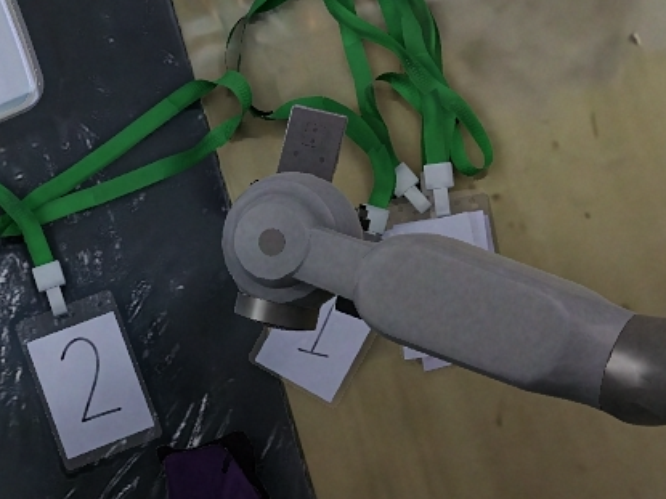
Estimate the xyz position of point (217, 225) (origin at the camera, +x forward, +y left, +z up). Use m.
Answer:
(4.417, 0.087, 0.018)

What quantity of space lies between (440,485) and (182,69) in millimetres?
374

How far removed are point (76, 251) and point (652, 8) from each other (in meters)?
0.470

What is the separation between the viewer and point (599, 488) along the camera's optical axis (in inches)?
171.49

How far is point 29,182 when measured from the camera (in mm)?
4435

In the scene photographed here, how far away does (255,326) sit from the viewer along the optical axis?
14.435ft

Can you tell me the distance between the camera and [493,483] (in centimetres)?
436.3

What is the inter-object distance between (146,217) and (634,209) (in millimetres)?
366

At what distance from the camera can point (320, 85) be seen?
4.433 metres

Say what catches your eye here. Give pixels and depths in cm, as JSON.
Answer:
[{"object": "white badge", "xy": [84, 369], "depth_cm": 440.1}]

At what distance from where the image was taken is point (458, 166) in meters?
4.403

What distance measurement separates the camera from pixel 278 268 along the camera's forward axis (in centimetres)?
398.5

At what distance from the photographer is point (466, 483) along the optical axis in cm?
436.4

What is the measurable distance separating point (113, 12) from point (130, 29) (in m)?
0.019

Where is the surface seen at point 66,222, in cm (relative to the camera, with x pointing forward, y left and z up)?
(442.7, 20.0, 2.1)
